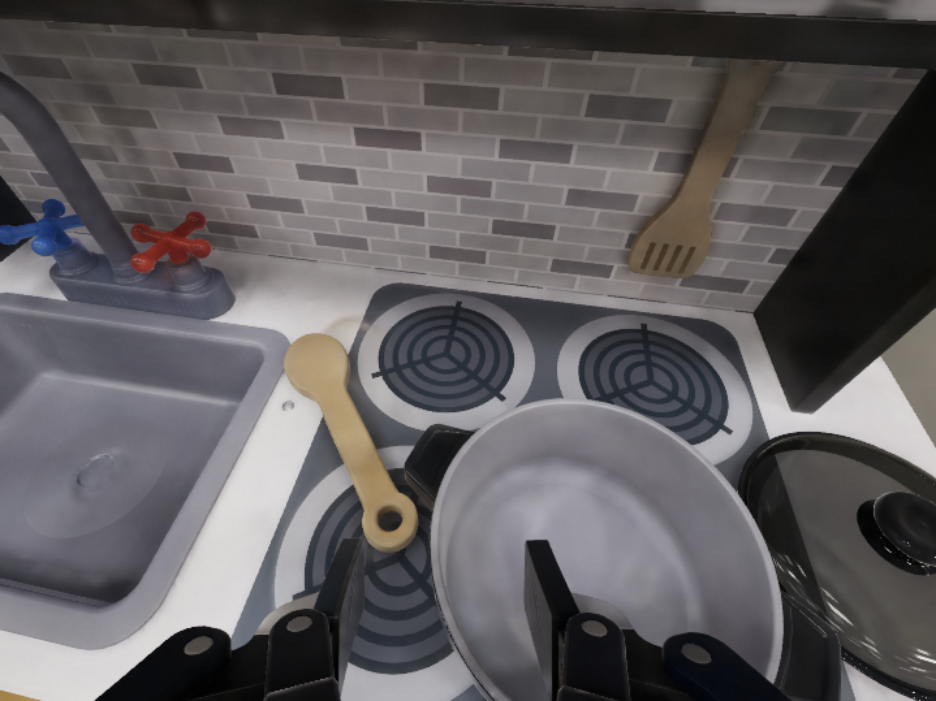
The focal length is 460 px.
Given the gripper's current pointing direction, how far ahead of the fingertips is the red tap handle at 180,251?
6.2 in.
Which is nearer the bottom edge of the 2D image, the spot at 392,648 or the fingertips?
The spot at 392,648.
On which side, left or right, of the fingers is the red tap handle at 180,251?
Left.
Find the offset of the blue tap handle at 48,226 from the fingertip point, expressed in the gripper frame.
Left: 10.3 in, then up: 5.5 in, then forward: 6.3 in.
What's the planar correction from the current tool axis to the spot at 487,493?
Right: 0.9 in, then down: 0.5 in.
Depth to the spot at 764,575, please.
6.4 in.
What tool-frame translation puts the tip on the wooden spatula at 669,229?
Right: 5.5 in, then up: 5.3 in, then forward: 5.6 in.
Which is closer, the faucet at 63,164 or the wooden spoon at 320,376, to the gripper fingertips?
The wooden spoon.
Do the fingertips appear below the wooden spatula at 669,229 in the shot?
Yes.
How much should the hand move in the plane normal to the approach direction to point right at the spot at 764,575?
Right: 4.5 in, then down: 0.5 in.
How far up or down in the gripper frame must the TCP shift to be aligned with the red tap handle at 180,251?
Up: 4.9 in.
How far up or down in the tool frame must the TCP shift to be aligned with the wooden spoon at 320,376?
Up: 1.7 in.
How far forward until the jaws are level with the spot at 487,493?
3.6 in.
